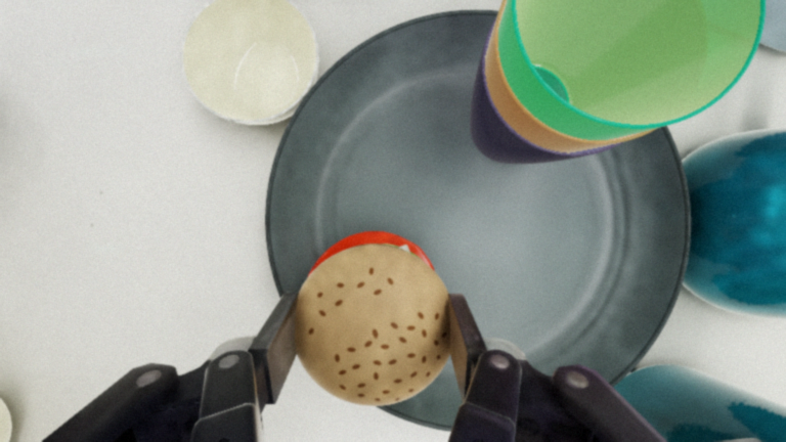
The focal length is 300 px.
Operator: Distance the end effector must still advance to draw even with the empty cream bowl @ <264, 56>?
Robot: approx. 4.7 in
Operator: Using the camera on the wrist, should the hand be nudged up or down to point right at the orange cup @ <519, 124>?
Robot: up
Operator: On which side, left or right, of the fingers is the dark purple cup @ <487, 135>?
Robot: right
Operator: what's the side-to-side gap from the fingers to the empty cream bowl @ <264, 56>
Robot: 3.3 in left
Operator: Lateral shift needed to align the end effector with the orange cup @ <519, 124>?
Robot: 2.3 in right
Operator: What distance separates the orange cup @ <519, 124> from the camera?
Robot: approx. 4.9 in
Operator: camera image wise should i go up or down to be aiming at the empty cream bowl @ <264, 56>
Robot: up
